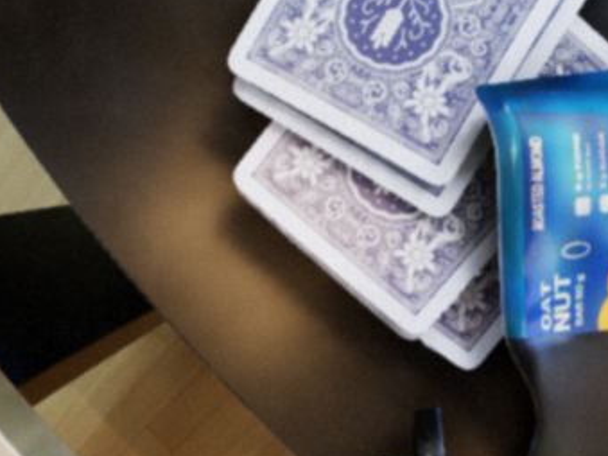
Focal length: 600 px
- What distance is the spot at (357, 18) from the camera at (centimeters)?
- 13.7 centimetres
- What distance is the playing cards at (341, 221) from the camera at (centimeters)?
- 14.7 centimetres
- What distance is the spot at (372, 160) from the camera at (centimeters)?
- 14.2 centimetres
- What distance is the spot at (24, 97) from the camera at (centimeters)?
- 17.7 centimetres
